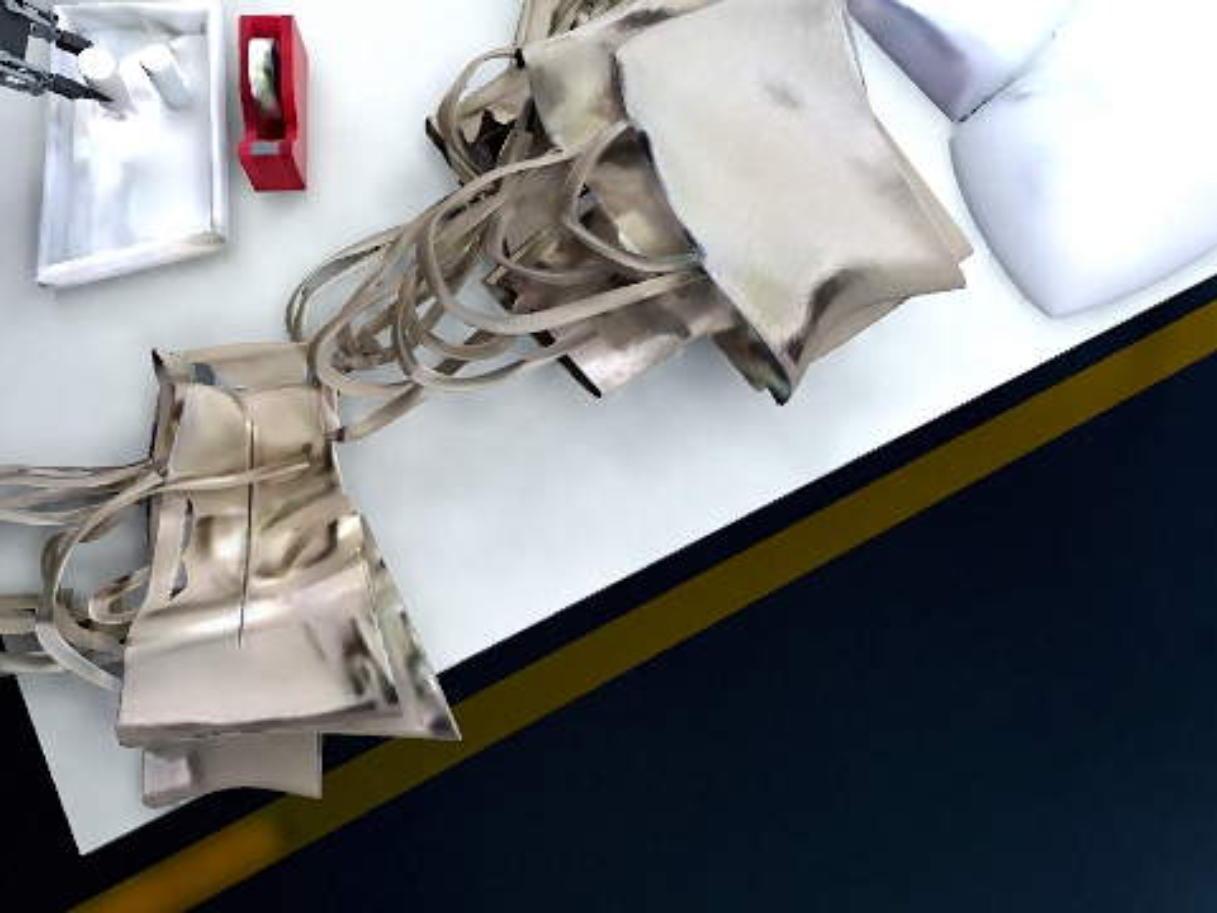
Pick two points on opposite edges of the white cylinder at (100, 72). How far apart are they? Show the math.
Actual size ≈ 7.3 cm
Edges: (87, 48), (121, 110)
Apparent size = √((121 − 87)² + (110 − 48)²) = 71 px
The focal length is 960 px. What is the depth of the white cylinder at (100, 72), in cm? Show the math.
Distance from the camera = focal length × actual size / apparent size = 960 × 7.3 / 71 = 98.7 cm
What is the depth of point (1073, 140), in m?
1.145
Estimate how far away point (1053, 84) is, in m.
1.181
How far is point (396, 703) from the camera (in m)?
0.875
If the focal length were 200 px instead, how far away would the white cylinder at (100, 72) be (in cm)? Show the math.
Distance from the camera = focal length × actual size / apparent size = 200 × 7.3 / 71 = 20.6 cm
